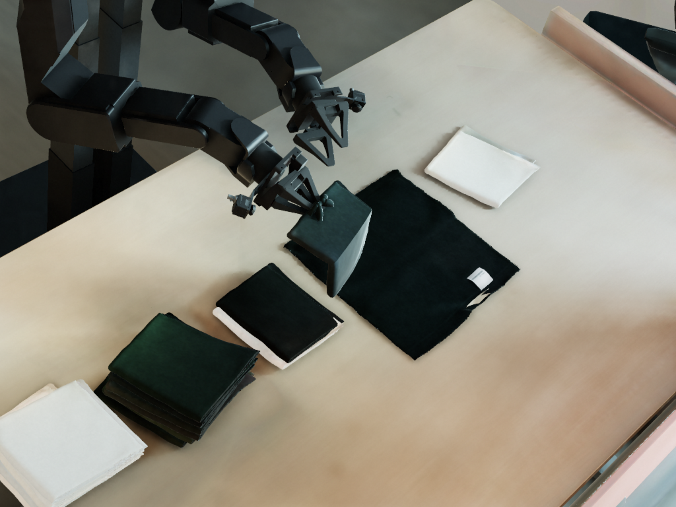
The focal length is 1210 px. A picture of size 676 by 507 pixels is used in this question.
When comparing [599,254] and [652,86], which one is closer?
[599,254]

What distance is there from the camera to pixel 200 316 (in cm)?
198.2

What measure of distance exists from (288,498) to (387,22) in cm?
232.3

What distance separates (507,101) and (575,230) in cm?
35.6

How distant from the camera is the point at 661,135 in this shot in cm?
252.3

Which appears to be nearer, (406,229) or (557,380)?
(557,380)

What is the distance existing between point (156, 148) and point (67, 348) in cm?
144.0

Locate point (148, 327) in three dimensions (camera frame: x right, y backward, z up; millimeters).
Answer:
(-290, -1857, -114)

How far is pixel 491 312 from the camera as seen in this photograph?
2108 mm

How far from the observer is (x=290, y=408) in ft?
6.22

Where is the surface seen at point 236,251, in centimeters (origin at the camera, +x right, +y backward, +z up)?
(-17.5, -208.8, 0.3)

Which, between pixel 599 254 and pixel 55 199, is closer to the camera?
pixel 599 254

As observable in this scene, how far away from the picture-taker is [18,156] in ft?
10.34

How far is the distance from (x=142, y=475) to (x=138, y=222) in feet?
1.63

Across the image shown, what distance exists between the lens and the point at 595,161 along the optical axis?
2428 mm

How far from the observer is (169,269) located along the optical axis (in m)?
2.04

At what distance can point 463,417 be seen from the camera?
194.9cm
